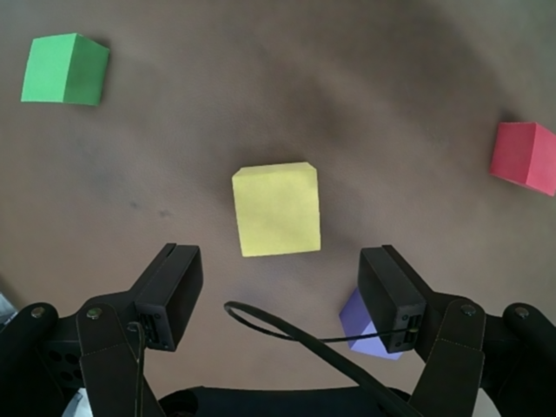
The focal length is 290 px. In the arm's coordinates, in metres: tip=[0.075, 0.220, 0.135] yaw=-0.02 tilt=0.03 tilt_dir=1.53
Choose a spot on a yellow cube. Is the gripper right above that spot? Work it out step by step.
Yellow cube: at (273, 208)
Spot straight below the gripper: (279, 212)
Error right in the image ≈ -0.005 m
Error up in the image ≈ 0.004 m
Image right, in the arm's axes = (cos(yaw), sin(yaw)) = (cos(-0.02), sin(-0.02)) = (1.000, -0.020)
Image up, in the arm's axes = (-sin(yaw), cos(yaw)) = (0.020, 1.000)
Move = error right × image right + error up × image up = -0.005 × (1.000, -0.020) + 0.004 × (0.020, 1.000) = (-0.005, 0.004) m
Target = tip + move = (0.075, 0.220) + (-0.005, 0.004) = (0.070, 0.224) m
Length of the move = √((-0.005)² + 0.004²) = 0.006 m
Lined up (within 0.02 m)? 0.006 < 0.02, so yes
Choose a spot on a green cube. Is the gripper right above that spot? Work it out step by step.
Green cube: at (65, 80)
Spot straight below the gripper: (279, 212)
Error right in the image ≈ -0.176 m
Error up in the image ≈ 0.112 m
Image right, in the arm's axes = (cos(yaw), sin(yaw)) = (cos(-0.02), sin(-0.02)) = (1.000, -0.020)
Image up, in the arm's axes = (-sin(yaw), cos(yaw)) = (0.020, 1.000)
Move = error right × image right + error up × image up = -0.176 × (1.000, -0.020) + 0.112 × (0.020, 1.000) = (-0.174, 0.116) m
Target = tip + move = (0.075, 0.220) + (-0.174, 0.116) = (-0.099, 0.336) m
Length of the move = √((-0.174)² + 0.116²) = 0.209 m
Lined up (within 0.02 m)? 0.209 ≥ 0.02, so no
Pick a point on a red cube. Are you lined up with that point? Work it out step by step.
Red cube: at (519, 149)
Spot straight below the gripper: (279, 212)
Error right in the image ≈ 0.236 m
Error up in the image ≈ 0.058 m
Image right, in the arm's axes = (cos(yaw), sin(yaw)) = (cos(-0.02), sin(-0.02)) = (1.000, -0.020)
Image up, in the arm's axes = (-sin(yaw), cos(yaw)) = (0.020, 1.000)
Move = error right × image right + error up × image up = 0.236 × (1.000, -0.020) + 0.058 × (0.020, 1.000) = (0.237, 0.053) m
Target = tip + move = (0.075, 0.220) + (0.237, 0.053) = (0.312, 0.273) m
Length of the move = √(0.237² + 0.053²) = 0.243 m
Lined up (within 0.02 m)? 0.243 ≥ 0.02, so no
